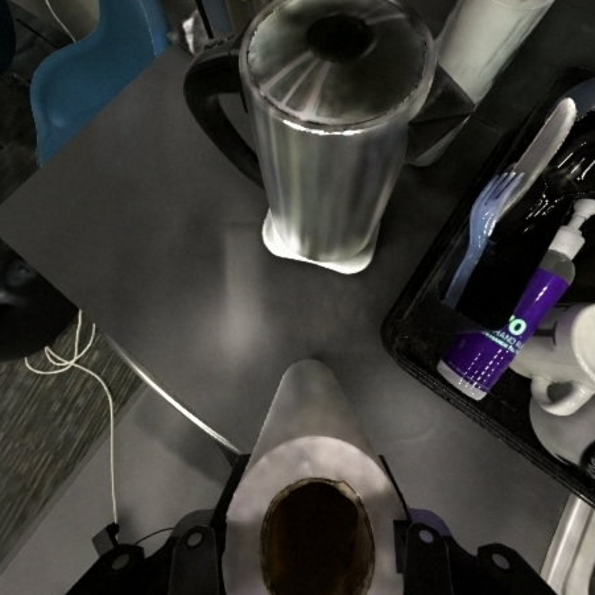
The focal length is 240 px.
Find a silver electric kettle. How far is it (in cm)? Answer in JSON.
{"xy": [319, 115], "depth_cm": 13.5}
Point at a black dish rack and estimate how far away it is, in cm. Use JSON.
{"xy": [585, 74], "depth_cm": 28.0}
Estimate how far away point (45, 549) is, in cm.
99.2
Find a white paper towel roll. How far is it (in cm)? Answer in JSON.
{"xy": [496, 31], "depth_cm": 21.3}
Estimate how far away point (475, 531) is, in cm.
28.0
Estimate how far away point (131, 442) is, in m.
1.076
